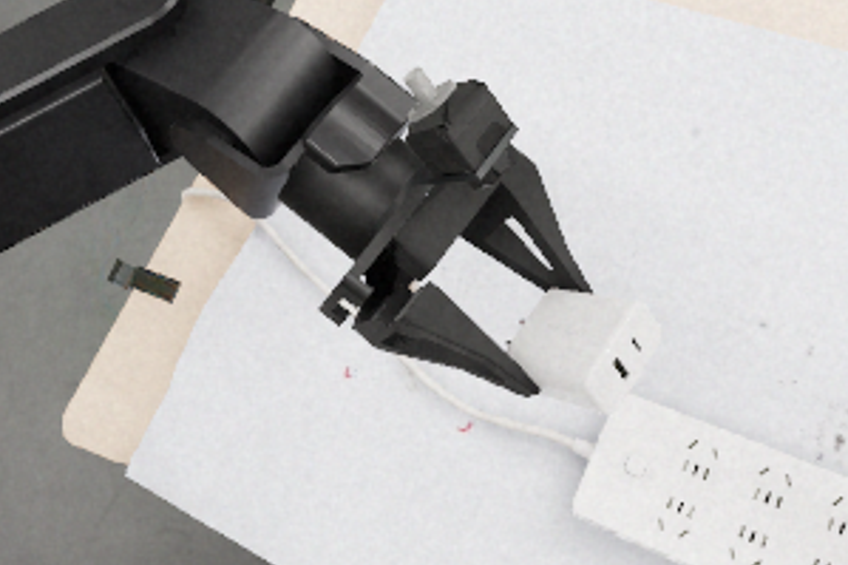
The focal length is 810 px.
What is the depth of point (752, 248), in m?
0.558
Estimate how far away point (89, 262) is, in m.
1.455
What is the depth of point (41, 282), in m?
1.471
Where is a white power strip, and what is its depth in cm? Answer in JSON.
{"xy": [710, 503], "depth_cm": 49.8}
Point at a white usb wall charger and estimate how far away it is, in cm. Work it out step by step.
Location: (568, 361)
Edge pixels: (533, 310), (637, 379)
Size in pixels = √((637 - 533)² + (379 - 310)²) = 125 px
True size ≈ 5.6 cm
Distance from the camera = focal length × true size / size in pixels = 810 × 5.6 / 125 = 36.3 cm
